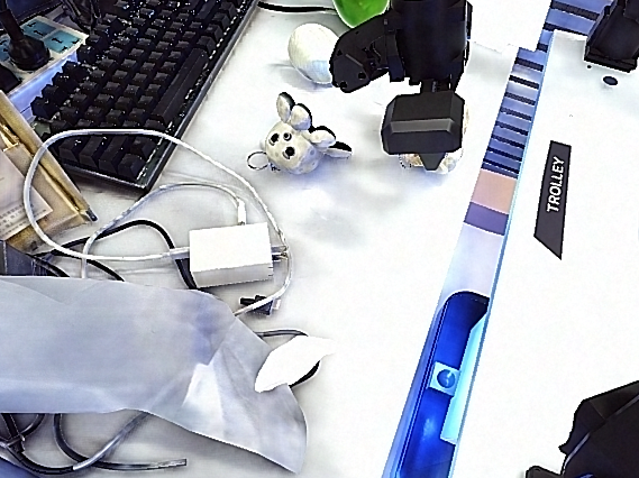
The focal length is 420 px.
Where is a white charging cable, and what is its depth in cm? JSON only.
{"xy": [182, 253], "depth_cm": 36.6}
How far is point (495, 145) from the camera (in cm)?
135.0
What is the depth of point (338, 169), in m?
0.453
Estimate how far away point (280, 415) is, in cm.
31.7
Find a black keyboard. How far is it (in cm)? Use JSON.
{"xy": [138, 79], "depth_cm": 44.5}
